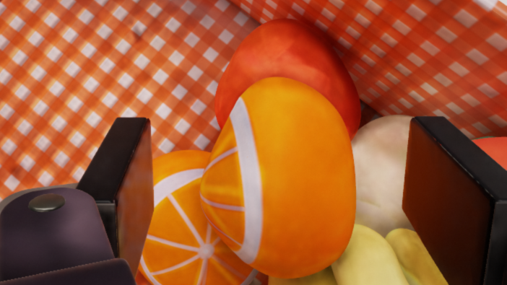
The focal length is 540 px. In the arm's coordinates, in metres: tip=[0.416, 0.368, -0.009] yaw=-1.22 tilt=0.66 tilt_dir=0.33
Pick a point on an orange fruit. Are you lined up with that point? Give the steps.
Orange fruit: at (281, 162)
Where the gripper would land, going straight down: (269, 181)
Gap right in the image ≈ 0.003 m
Gap up in the image ≈ 0.004 m
Image right, in the arm's axes = (cos(yaw), sin(yaw)) = (cos(-1.22), sin(-1.22)) = (0.344, -0.939)
Image up, in the arm's axes = (-sin(yaw), cos(yaw)) = (0.939, 0.344)
Move = gap right × image right + gap up × image up = 0.003 × (0.344, -0.939) + 0.004 × (0.939, 0.344) = (0.005, -0.001) m
Goal = tip + move = (0.416, 0.368) + (0.005, -0.001) = (0.421, 0.367) m
Distance to move = √(0.005² + (-0.001)²) = 0.005 m
Lined up (within 0.02 m)? 0.005 < 0.02, so yes
